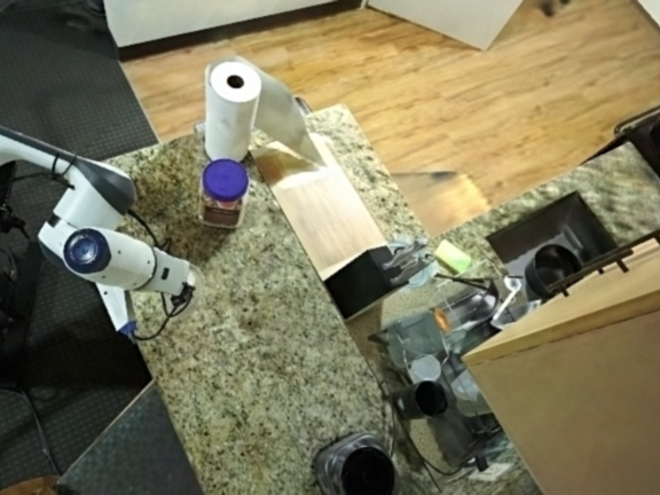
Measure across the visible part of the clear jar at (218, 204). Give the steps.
Actual size ≈ 11.5 cm
Opposite edges: (199, 201), (244, 209)
Apparent size = √((244 − 199)² + (209 − 201)²) = 46 px
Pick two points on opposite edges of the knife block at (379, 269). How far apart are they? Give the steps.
Actual size ≈ 13.9 cm
Opposite edges: (367, 249), (394, 293)
Apparent size = √((394 − 367)² + (293 − 249)²) = 52 px
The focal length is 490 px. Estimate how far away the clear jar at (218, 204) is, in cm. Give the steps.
Distance from the camera = focal length × actual size ÷ apparent size = 490 × 11.5 ÷ 46 = 122.5 cm
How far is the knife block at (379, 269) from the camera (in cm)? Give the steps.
Distance from the camera = focal length × actual size ÷ apparent size = 490 × 13.9 ÷ 52 = 131.0 cm
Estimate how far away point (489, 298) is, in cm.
139.4
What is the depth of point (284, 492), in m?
1.13
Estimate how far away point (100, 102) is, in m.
2.49
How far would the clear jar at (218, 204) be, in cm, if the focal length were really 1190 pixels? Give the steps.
Distance from the camera = focal length × actual size ÷ apparent size = 1190 × 11.5 ÷ 46 = 297.5 cm
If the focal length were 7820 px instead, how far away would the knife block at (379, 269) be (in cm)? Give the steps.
Distance from the camera = focal length × actual size ÷ apparent size = 7820 × 13.9 ÷ 52 = 2090.3 cm
